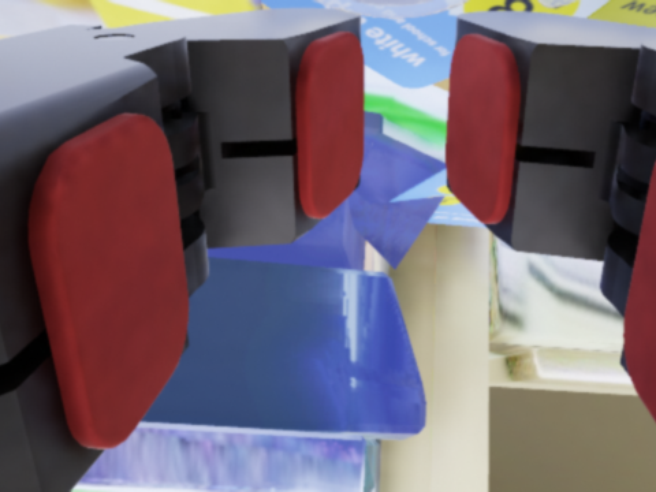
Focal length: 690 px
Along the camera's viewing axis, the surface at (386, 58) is 18.7 centimetres out.
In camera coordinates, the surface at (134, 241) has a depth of 7.7 centimetres.
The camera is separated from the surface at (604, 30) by 12.5 centimetres.
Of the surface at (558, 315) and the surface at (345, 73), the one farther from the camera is the surface at (558, 315).
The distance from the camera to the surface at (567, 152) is 12.3 centimetres.
